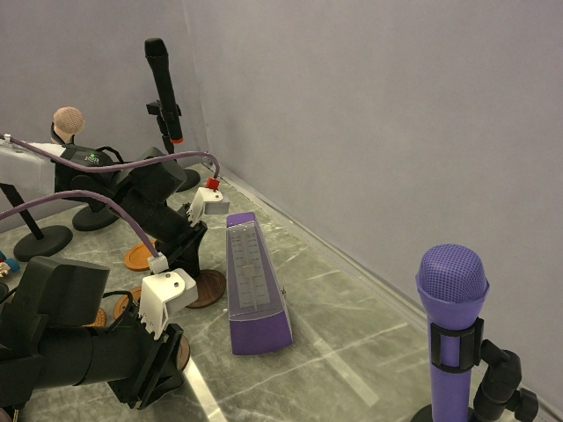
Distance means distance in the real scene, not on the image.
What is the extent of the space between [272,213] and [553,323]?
0.56m

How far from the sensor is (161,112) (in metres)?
0.81

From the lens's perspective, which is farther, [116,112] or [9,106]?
[116,112]

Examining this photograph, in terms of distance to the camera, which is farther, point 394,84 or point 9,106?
point 9,106

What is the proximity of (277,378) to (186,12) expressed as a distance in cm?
89.1

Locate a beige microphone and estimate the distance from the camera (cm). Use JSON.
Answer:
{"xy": [63, 120], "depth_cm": 59.3}

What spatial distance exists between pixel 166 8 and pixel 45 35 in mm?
286

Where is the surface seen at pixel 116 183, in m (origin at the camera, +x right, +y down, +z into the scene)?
(-0.242, -0.041, 0.492)

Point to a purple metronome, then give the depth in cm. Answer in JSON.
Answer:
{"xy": [274, 332], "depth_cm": 48.3}

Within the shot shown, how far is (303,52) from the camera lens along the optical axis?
0.55 m

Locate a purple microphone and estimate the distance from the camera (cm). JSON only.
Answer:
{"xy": [452, 273], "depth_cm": 23.1}

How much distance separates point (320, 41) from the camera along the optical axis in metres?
0.51

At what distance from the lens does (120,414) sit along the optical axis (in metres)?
0.44

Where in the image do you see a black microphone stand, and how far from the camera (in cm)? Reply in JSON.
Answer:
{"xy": [490, 390], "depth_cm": 27.6}

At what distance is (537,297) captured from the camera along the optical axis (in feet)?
1.25

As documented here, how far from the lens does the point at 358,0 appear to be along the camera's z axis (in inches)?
16.90

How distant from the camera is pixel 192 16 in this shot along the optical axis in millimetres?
853

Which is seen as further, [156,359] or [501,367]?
[156,359]

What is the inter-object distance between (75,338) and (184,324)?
0.23m

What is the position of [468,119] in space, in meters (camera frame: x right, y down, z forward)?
(0.206, -0.102, 0.370)

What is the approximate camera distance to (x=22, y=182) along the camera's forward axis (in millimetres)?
451
